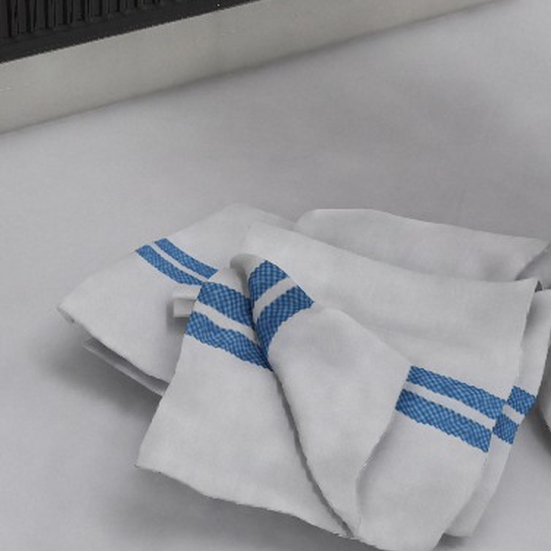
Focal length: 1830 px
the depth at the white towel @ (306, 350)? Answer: 78.5 cm.
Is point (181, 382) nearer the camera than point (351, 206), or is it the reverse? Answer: Point (181, 382).
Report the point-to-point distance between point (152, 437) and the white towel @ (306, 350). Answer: 7.7 cm.
